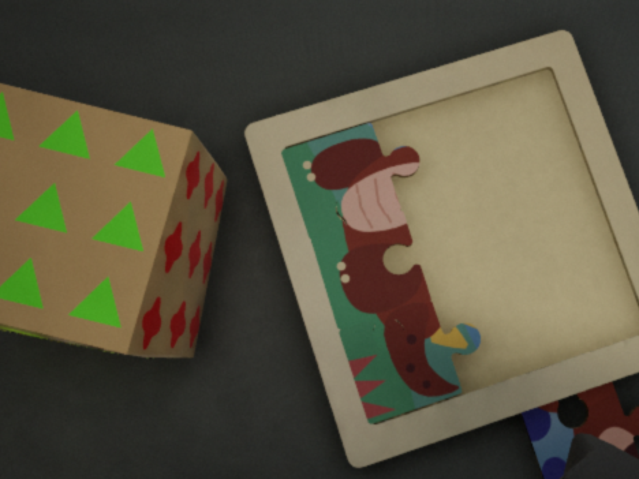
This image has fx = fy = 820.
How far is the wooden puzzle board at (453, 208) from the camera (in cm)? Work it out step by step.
Physical size ≈ 11.0 cm
Edges: (409, 76), (521, 411)
Size in the image = √((521 − 409)² + (411 − 76)²) = 353 px
Distance = focal length × physical size ÷ size in the image = 820 × 11.0 ÷ 353 = 25.6 cm
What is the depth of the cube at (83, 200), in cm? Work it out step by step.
Physical size ≈ 5.7 cm
Edges: (56, 339), (102, 109)
Size in the image = √((102 − 56)² + (339 − 109)²) = 235 px
Distance = focal length × physical size ÷ size in the image = 820 × 5.7 ÷ 235 = 19.9 cm
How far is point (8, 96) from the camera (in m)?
0.20
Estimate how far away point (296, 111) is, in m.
0.26
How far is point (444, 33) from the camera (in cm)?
26.7
